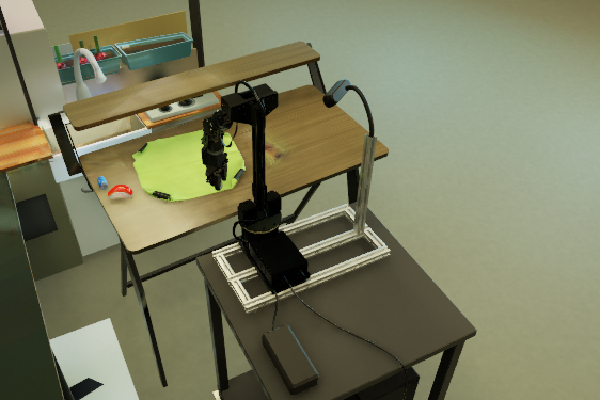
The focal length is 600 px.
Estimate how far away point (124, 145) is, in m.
1.736
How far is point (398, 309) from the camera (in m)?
1.326
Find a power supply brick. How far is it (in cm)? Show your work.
Location: (288, 364)
Opposite edges: (273, 329), (307, 389)
Apparent span = sqrt((307 - 273)^2 + (389 - 329)^2) = 69 px
Real span ≈ 14.0 cm
Depth = focal length * real span / apparent span = 600 * 14.0 / 69 = 121.7 cm
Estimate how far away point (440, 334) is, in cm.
127.9
